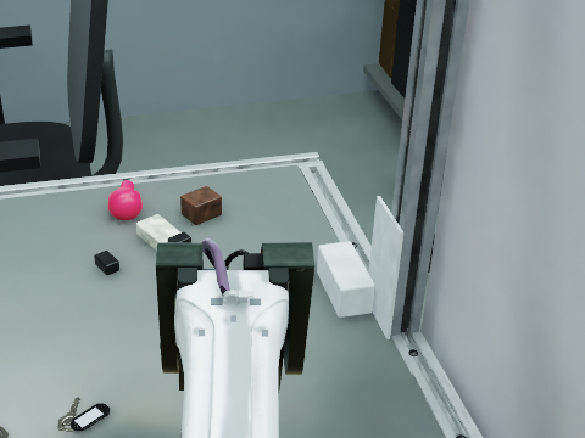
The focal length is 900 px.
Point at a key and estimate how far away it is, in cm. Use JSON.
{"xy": [89, 414], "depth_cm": 102.0}
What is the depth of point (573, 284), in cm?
76.5
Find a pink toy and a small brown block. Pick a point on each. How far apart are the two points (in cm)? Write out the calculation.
Pink toy: pixel (122, 197), depth ≈ 133.3 cm
Small brown block: pixel (210, 203), depth ≈ 132.9 cm
Difference across the image ≈ 13.1 cm
Depth difference = 133.3 - 132.9 = 0.4 cm
Distance = sqrt(difference across the image^2 + depth difference^2) = sqrt(13.1^2 + 0.4^2) = 13.1 cm
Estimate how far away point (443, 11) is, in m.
0.886
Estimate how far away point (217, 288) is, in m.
0.497
